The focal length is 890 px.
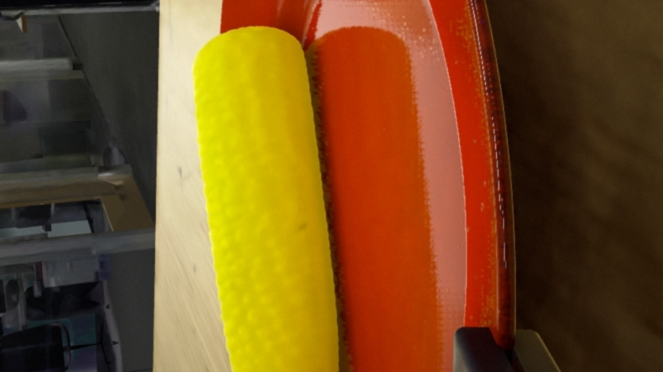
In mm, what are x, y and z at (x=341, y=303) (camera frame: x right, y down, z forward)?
(3, 41, 309)

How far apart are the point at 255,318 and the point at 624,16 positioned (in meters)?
0.157

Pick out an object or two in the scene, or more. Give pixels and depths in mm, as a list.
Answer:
- yellow corn (235, 151): 303 mm

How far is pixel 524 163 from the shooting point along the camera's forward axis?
22.8cm

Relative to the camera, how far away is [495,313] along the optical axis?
0.159 meters

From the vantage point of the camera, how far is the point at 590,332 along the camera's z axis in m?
0.209

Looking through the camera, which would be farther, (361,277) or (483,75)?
(361,277)

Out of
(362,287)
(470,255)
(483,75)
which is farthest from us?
(362,287)

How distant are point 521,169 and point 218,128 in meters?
0.118

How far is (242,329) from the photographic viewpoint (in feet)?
0.973

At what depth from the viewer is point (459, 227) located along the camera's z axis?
0.714 ft

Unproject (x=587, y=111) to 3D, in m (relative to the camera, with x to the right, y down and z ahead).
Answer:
(0.058, -0.017, 0.204)

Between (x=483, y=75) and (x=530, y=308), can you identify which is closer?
(x=483, y=75)

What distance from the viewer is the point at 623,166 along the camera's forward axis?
194 mm

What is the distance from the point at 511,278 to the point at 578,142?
0.064 m

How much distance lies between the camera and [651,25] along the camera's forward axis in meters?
0.183

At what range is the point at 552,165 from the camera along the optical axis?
217 mm

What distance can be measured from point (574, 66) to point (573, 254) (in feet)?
0.145
